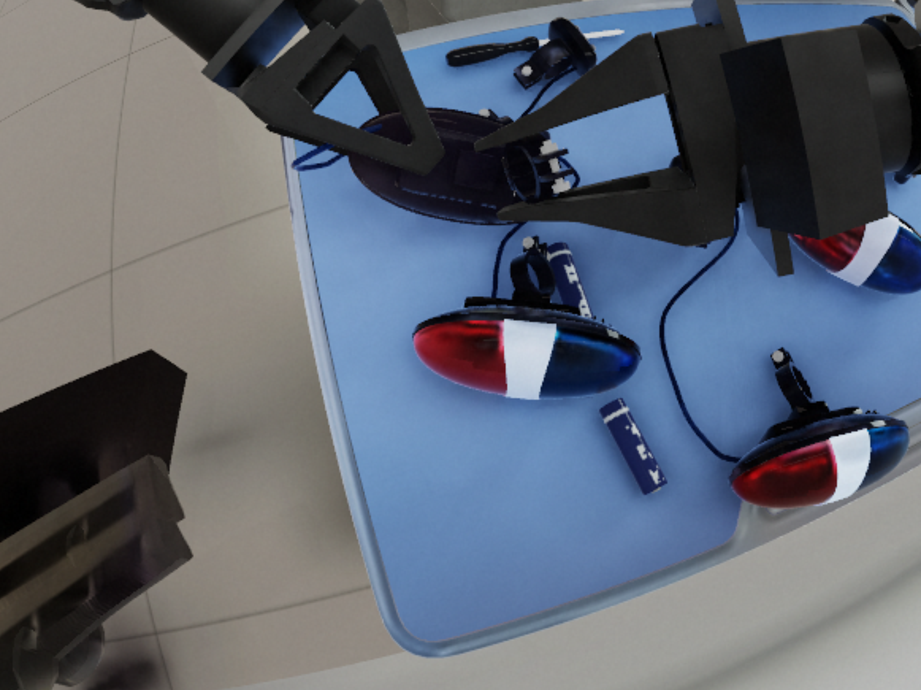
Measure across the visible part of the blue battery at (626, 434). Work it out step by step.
Real size: about 5.0 cm
Opposite edges: (609, 403), (657, 491)
Size in pixels = sqrt((657 - 609)^2 + (491 - 403)^2) = 100 px
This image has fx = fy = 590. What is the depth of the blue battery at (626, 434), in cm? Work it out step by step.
Distance = focal length * real size / size in pixels = 590 * 5.0 / 100 = 29.5 cm
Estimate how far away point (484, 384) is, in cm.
27.4
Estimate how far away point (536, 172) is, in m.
0.20
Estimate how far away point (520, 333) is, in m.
0.26
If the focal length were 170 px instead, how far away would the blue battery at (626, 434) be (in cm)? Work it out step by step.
Distance = focal length * real size / size in pixels = 170 * 5.0 / 100 = 8.5 cm
